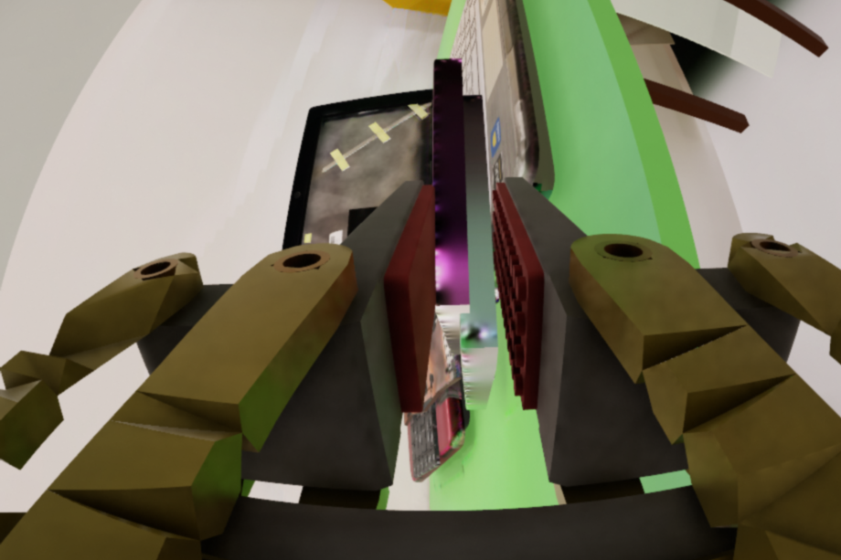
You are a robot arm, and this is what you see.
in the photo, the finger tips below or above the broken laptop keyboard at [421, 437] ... above
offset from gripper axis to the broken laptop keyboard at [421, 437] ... 4 cm to the left and 29 cm down
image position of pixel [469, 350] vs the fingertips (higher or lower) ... lower
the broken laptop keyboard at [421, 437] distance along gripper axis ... 22 cm
